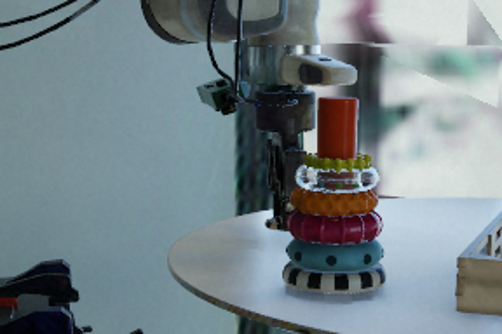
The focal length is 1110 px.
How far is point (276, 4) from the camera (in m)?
1.28
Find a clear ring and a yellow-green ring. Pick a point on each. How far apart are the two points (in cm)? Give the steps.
Clear ring: at (328, 178), depth ≈ 107.4 cm
Yellow-green ring: at (340, 164), depth ≈ 108.0 cm
Offset in the image plane ≈ 1.8 cm
Depth offset = 108.0 − 107.4 = 0.6 cm
Straight-line distance = √(offset in the image plane² + depth offset²) = √(1.8² + 0.6²) = 1.9 cm
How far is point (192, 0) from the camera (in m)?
1.25
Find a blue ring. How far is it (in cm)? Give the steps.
Position in the image: (358, 256)
Opposite edges: (288, 254), (383, 254)
Apparent span = 383 − 288 = 95 px
Physical span ≈ 9.5 cm
Depth = focal length × physical span ÷ apparent span = 1110 × 9.5 ÷ 95 = 111.0 cm
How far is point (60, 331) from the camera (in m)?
1.03
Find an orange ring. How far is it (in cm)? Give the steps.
Position in the image: (347, 200)
Opposite edges: (289, 199), (378, 204)
Apparent span = √((378 − 289)² + (204 − 199)²) = 89 px
Physical span ≈ 8.8 cm
Depth = focal length × physical span ÷ apparent span = 1110 × 8.8 ÷ 89 = 109.8 cm
